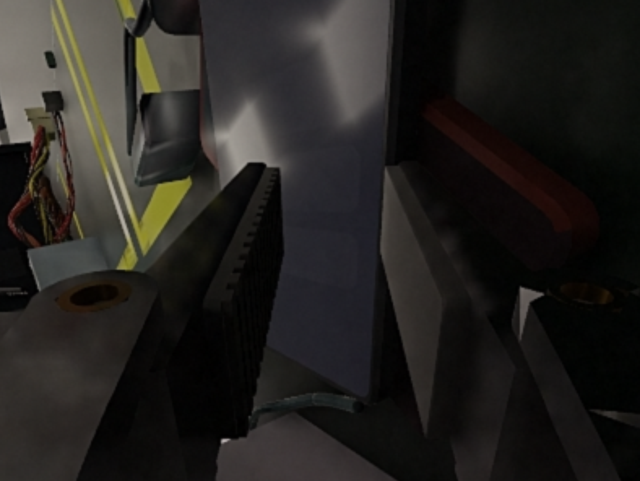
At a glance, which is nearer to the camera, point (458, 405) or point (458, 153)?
point (458, 405)

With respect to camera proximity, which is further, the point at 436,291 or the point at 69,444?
the point at 436,291

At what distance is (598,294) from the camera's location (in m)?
0.042

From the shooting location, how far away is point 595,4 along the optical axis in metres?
0.094

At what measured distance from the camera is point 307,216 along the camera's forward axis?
147 millimetres

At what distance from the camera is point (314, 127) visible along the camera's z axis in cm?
13.4

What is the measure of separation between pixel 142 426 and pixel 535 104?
0.098 metres

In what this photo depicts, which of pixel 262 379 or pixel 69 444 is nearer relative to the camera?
pixel 69 444

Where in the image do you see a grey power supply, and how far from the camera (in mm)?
[54,255], 645 mm

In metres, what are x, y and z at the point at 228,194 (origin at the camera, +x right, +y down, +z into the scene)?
(-0.016, -0.007, 0.087)

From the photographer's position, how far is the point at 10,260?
3.181ft

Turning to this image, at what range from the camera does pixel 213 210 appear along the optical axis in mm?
78

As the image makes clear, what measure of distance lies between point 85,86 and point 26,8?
0.895ft

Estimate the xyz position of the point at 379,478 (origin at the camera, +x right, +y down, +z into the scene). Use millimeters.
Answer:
(23, 94, 179)

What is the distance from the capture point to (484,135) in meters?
0.108

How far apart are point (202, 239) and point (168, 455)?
3.1 centimetres

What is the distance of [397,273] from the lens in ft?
0.287

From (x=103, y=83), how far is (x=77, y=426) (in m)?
0.447
